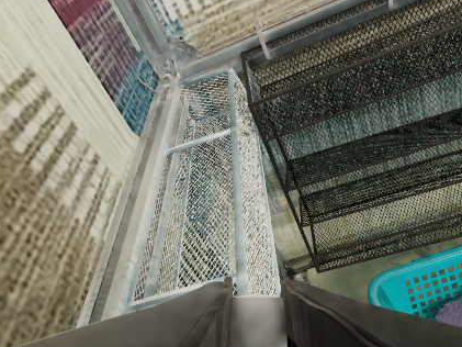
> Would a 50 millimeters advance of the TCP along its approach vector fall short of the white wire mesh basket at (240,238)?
Yes.
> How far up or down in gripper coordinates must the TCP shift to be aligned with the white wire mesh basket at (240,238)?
Down 30 millimeters.
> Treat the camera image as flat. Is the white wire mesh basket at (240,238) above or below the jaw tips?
Above.
